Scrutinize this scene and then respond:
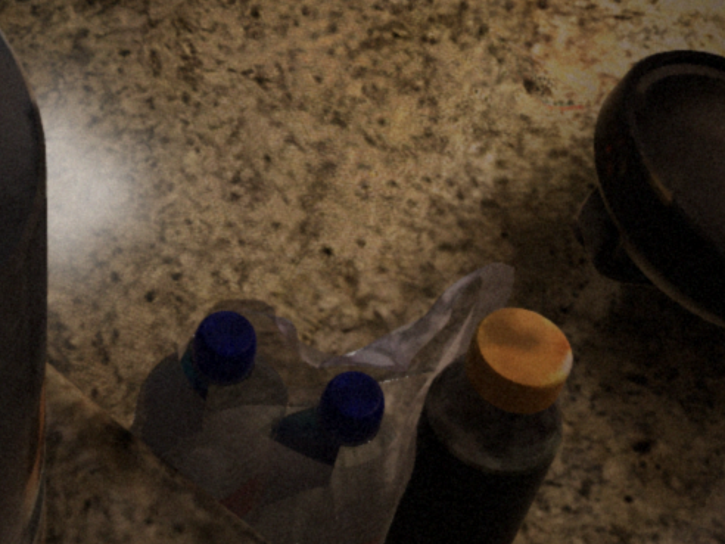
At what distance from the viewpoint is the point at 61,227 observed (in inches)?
41.56

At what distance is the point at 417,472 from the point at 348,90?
1.261ft

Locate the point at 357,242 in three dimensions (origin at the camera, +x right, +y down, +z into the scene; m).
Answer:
(-0.003, -0.019, 1.085)

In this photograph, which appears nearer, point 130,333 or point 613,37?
point 130,333

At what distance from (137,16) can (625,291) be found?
38.6 cm

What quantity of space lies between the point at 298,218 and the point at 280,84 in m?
0.12

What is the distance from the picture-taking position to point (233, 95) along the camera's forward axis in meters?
1.14

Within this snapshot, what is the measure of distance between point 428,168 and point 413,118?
0.04 m

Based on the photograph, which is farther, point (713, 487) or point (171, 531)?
point (713, 487)

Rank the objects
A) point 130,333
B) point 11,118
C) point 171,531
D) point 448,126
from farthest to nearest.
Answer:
point 448,126
point 130,333
point 171,531
point 11,118

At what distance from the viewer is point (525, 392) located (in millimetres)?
767

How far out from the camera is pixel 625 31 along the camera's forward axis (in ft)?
4.06

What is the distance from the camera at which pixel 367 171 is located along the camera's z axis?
112.1cm

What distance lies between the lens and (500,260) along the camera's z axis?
1095mm

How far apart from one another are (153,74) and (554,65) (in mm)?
287

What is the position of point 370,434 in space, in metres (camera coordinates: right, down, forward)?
(0.004, 0.078, 0.810)

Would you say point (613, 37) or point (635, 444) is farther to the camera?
point (613, 37)

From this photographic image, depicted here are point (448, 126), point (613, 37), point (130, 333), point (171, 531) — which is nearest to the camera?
point (171, 531)

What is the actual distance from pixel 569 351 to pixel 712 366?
32.0cm

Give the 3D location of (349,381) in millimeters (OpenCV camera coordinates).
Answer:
(-6, 52, 806)

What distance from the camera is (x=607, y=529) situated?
0.99 m

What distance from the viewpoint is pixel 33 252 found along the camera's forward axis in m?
0.57

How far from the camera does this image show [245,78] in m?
1.15
